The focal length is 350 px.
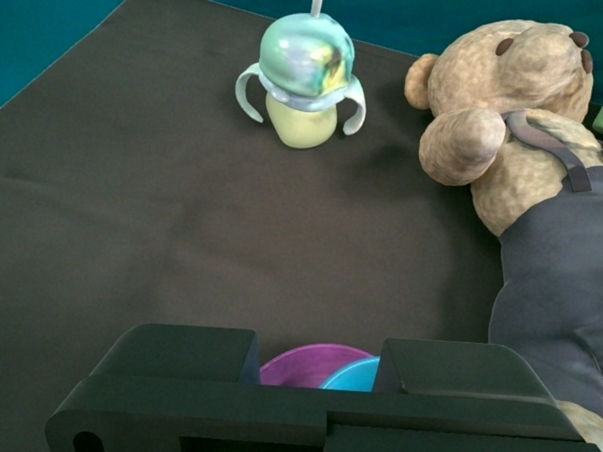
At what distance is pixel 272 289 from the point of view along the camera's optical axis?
27.1 cm

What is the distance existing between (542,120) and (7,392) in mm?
431

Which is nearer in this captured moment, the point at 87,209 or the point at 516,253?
the point at 516,253

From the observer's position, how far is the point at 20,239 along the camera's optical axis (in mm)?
270

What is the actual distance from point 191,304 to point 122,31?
357 mm

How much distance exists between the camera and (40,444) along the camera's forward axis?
0.674ft

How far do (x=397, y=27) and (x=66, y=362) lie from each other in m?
0.498

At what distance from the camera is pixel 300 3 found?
465 mm

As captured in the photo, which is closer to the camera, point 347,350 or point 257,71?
point 347,350

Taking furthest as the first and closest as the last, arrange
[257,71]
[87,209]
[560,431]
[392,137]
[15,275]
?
[392,137] → [257,71] → [87,209] → [15,275] → [560,431]

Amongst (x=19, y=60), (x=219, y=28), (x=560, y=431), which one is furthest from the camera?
(x=19, y=60)

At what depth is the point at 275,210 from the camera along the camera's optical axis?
0.310m

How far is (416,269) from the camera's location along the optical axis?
0.966 feet

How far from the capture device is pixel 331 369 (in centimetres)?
23.1

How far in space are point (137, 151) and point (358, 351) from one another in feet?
0.864

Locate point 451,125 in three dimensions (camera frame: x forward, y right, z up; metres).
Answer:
(0.233, 0.100, 0.067)

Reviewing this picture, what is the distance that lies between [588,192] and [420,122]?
0.613 ft

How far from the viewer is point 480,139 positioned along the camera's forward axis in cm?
20.6

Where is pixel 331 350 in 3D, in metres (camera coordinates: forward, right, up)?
(0.211, 0.018, -0.075)

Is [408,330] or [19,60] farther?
[19,60]

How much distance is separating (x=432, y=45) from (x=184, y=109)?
0.330m

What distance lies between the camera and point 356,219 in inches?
12.37

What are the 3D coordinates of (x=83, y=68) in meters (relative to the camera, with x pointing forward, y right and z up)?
(0.378, -0.234, 0.169)
